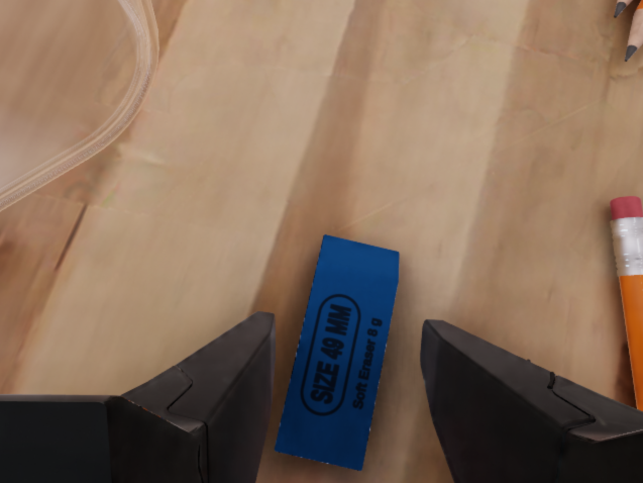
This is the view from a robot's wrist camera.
The along-axis distance from the fingertips to the spot at (424,29) works out to 4.4 cm.
The range from the camera to the orange pencil located at (632,243) is 12.0 cm.
Relative to where the jaws point in the wrist view, the orange pencil located at (632,243) is 1.8 cm up.
The orange pencil located at (632,243) lies to the gripper's right.
The gripper's vertical error to the spot at (424,29), expressed in its own frame, is 7.0 cm up.
For the tool tip to get to the spot at (230,0), move it 2.9 cm to the left, 7.8 cm up and 4.7 cm forward.
The Euclidean distance from the gripper fingertips to the spot at (162,230) is 5.2 cm.
